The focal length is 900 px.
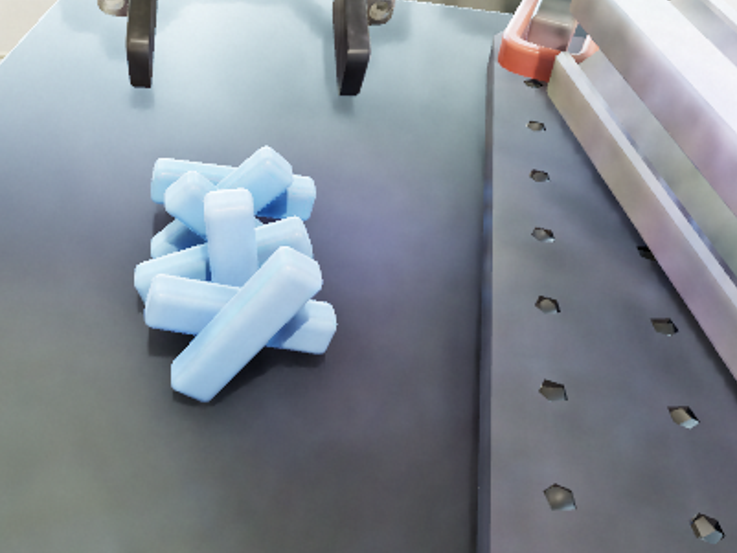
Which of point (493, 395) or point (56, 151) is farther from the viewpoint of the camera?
point (56, 151)

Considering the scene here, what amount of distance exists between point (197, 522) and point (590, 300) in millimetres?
101

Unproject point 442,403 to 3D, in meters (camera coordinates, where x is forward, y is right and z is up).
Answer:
(0.202, 0.015, -0.027)

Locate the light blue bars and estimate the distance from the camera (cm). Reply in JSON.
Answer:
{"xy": [201, 285], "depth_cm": 18.5}

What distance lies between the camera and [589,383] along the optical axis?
19.5 centimetres

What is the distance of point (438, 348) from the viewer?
0.214 meters

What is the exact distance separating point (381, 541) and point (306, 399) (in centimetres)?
3.5

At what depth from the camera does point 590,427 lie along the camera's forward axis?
18.6cm

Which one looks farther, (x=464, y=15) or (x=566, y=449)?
(x=464, y=15)

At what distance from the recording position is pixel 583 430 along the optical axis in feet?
0.608

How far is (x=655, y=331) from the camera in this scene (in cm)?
20.9

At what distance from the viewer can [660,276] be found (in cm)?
22.3

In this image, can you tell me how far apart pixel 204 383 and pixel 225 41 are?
0.165 metres

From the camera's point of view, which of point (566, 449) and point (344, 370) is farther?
point (344, 370)

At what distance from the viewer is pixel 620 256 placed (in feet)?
0.745

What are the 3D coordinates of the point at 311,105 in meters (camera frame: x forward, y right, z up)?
(0.285, -0.018, 0.055)

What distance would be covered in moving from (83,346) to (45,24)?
0.518 feet

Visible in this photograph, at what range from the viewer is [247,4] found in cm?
33.4
